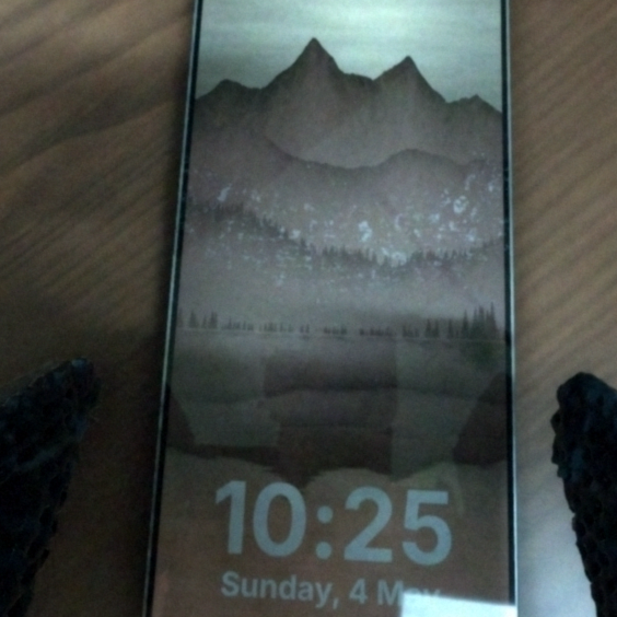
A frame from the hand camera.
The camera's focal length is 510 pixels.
measured depth of the smartphone seen at (x=311, y=449)	11 cm
the surface at (x=290, y=177) z distance from camera	12 cm
depth of the surface at (x=134, y=441)	12 cm
estimated depth of the surface at (x=486, y=43)	12 cm
the surface at (x=236, y=534) depth estimate	11 cm
farther from viewpoint the surface at (x=595, y=435) vs the surface at (x=208, y=282)	The surface at (x=208, y=282)
the surface at (x=54, y=213) depth from viewpoint	13 cm
